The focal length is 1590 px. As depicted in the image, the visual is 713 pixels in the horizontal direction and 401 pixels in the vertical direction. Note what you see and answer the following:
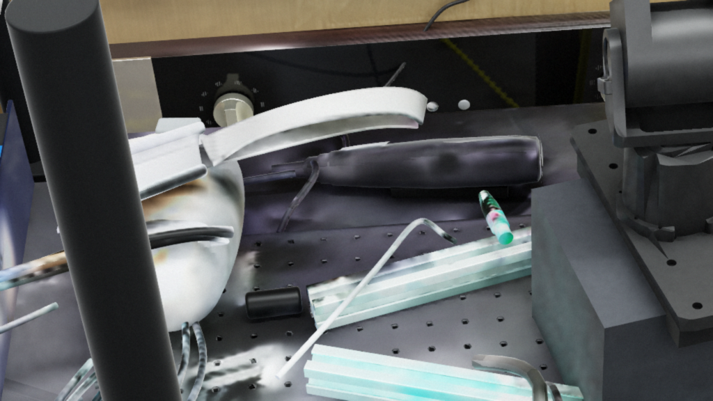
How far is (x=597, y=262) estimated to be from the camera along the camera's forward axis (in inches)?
39.57

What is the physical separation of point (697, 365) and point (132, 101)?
0.682 meters

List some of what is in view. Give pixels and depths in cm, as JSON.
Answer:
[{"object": "white headset", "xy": [195, 275], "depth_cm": 111.5}]

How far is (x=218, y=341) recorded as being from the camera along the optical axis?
3.764ft

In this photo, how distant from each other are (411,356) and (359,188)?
8.36 inches

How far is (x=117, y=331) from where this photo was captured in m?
0.629

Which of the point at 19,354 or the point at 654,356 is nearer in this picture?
the point at 654,356

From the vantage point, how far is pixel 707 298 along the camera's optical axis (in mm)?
943

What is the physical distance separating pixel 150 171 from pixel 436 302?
0.228 meters

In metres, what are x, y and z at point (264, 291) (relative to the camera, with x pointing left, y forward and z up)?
(0.067, 1.158, -0.066)

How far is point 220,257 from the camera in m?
1.137

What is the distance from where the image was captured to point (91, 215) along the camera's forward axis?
1.939 ft

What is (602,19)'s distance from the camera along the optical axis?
1.458m

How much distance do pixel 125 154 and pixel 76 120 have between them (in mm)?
30

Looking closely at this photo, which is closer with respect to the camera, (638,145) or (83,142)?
(83,142)

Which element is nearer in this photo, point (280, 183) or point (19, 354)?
point (19, 354)

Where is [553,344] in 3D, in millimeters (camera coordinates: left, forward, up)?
(-136, 1093, -99)

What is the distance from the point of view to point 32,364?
1.162 meters
